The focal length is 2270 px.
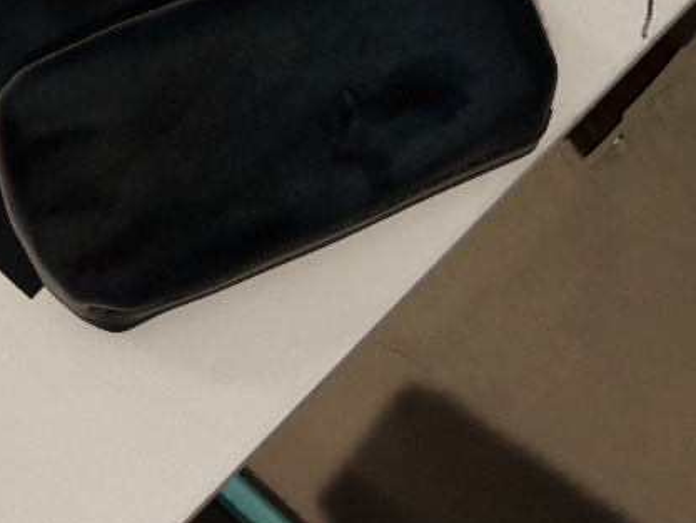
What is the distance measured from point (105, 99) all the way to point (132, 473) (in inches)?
5.47

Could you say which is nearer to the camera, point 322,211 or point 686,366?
point 322,211

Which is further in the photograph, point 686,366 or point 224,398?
point 686,366

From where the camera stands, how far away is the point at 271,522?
1.542 metres

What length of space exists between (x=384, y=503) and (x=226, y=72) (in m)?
0.822

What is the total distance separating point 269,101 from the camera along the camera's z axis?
31.51 inches

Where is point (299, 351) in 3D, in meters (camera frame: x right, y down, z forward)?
(-0.018, 0.033, 0.840)

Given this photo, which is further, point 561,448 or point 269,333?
point 561,448

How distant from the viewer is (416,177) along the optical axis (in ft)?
2.641

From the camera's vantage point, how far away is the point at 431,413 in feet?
5.235

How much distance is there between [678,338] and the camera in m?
1.606

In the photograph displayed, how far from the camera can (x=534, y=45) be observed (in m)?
0.807

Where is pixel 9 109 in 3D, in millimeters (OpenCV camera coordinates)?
(-121, -54, 810)

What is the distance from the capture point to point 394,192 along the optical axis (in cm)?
80.8

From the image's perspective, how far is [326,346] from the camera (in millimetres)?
840

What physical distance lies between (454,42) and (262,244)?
99 millimetres

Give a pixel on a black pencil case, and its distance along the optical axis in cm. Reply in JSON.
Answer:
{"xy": [189, 131], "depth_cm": 79.9}
